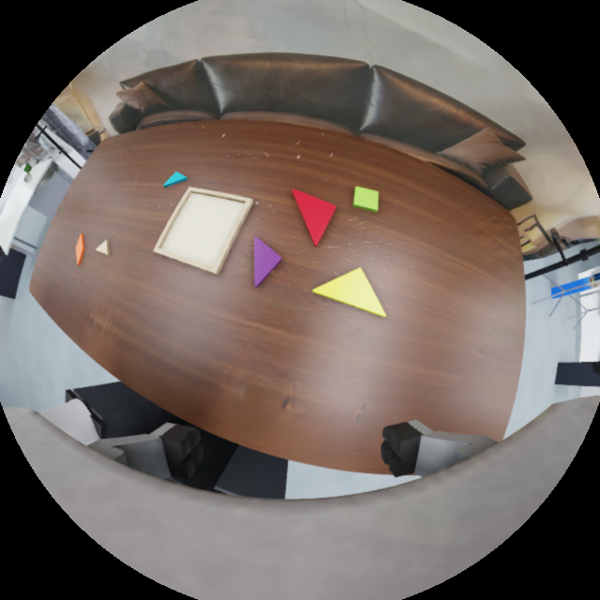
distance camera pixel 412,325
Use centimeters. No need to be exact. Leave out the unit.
35
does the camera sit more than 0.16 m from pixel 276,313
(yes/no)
Yes.
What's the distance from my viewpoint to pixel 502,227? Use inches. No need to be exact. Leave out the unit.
15
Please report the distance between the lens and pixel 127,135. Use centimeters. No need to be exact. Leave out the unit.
45
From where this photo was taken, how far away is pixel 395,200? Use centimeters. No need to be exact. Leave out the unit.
39
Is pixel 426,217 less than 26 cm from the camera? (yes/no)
No.
